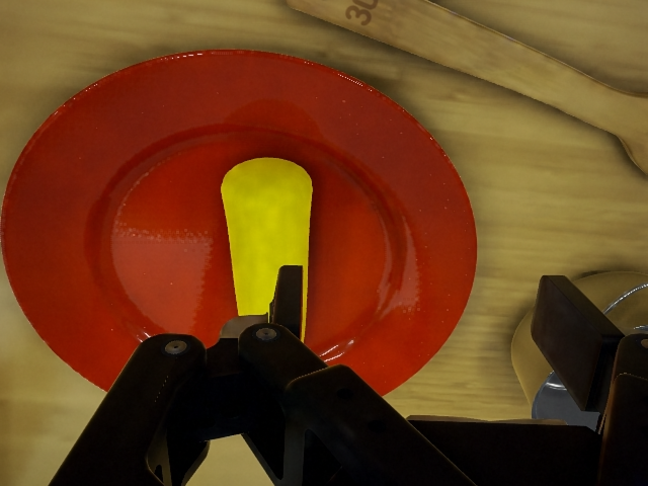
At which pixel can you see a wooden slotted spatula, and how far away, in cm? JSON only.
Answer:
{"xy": [489, 46], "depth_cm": 24.9}

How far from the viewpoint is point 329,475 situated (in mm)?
103

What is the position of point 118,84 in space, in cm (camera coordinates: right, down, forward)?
(-8.9, -6.9, 23.8)

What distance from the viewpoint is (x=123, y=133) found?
25.8 cm

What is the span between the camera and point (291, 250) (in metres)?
0.27

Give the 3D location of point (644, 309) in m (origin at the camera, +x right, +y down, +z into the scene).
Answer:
(0.181, 0.037, 0.308)

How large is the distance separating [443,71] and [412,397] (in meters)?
0.24

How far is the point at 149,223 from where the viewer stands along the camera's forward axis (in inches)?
11.91

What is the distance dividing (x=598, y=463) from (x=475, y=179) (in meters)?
0.23

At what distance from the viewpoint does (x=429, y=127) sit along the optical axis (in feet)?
0.92

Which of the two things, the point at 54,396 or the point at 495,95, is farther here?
the point at 54,396

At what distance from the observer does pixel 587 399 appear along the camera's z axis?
0.438 feet

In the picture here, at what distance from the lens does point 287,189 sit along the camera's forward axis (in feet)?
0.83

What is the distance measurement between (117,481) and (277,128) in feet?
0.68

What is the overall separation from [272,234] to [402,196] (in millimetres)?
73

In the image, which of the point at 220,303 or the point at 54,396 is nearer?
the point at 220,303

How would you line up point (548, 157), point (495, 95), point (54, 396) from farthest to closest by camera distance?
point (54, 396)
point (548, 157)
point (495, 95)

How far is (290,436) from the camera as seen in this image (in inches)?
3.97
